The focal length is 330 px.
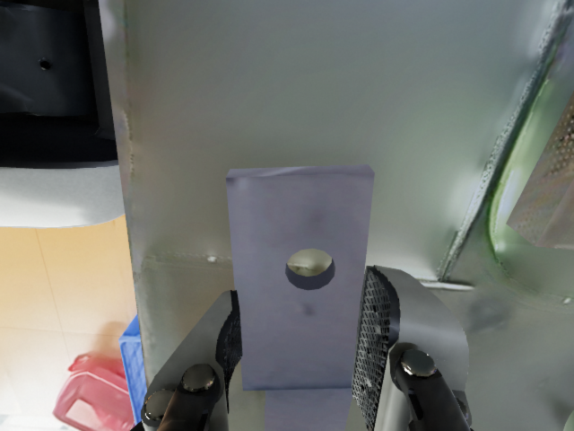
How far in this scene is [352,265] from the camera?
0.122 meters

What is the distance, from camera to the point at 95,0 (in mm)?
555

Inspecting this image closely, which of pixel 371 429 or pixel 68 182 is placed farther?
pixel 68 182

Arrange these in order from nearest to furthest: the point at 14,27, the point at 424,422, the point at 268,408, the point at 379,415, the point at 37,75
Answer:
the point at 424,422 → the point at 379,415 → the point at 268,408 → the point at 14,27 → the point at 37,75

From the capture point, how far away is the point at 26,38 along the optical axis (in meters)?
0.549

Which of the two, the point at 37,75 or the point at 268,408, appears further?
the point at 37,75

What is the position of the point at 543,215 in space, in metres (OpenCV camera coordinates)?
(0.102, 0.000, 0.131)

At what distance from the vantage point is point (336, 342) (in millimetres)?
139

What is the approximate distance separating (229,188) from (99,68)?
2.117 feet

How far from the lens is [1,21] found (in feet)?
1.723

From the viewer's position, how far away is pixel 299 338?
0.138 meters

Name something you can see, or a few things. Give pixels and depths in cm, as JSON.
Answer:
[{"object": "rectangular plate", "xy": [308, 327], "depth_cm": 13.5}]

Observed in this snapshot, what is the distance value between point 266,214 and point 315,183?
2.0 cm

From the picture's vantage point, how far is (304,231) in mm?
116

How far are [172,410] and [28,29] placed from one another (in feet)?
2.345

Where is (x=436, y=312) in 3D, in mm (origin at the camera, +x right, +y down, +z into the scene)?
(40, 26, 87)

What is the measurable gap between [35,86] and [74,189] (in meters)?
0.196

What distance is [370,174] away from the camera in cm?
10.7
